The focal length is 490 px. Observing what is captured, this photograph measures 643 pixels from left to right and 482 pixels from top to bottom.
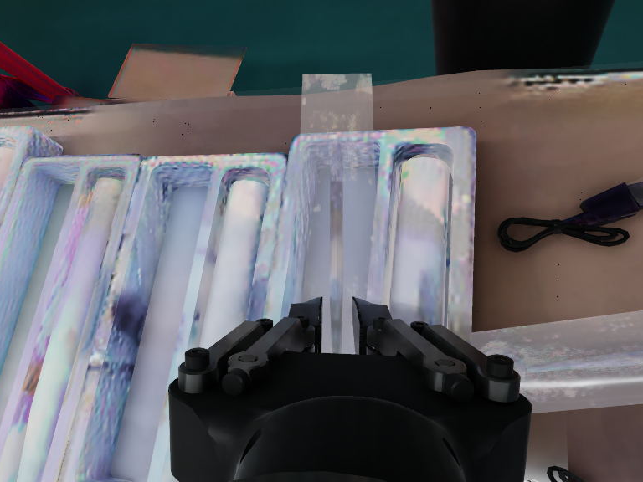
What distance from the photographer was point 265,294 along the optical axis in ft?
0.88

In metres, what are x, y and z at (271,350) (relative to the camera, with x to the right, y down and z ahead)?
(-0.014, 0.031, 0.138)

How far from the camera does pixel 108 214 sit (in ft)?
1.05

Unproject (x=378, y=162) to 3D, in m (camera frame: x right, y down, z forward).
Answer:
(0.035, -0.049, 0.304)

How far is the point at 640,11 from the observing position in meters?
1.16

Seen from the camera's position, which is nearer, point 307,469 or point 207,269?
point 307,469

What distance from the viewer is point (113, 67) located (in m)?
1.56

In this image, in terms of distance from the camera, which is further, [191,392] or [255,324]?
[255,324]

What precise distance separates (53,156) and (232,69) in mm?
764

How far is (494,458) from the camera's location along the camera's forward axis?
0.371 ft

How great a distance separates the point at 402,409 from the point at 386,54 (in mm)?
1321

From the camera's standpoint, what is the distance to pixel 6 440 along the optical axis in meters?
0.28

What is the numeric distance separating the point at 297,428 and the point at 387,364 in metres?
0.06

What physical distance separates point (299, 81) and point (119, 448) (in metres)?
1.20

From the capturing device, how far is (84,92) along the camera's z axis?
1.56m

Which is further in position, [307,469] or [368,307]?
[368,307]

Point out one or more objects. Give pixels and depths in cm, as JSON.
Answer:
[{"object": "white tray", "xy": [56, 278], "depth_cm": 31.1}, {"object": "black cord", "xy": [611, 199], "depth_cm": 26.2}]

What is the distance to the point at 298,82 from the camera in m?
1.34
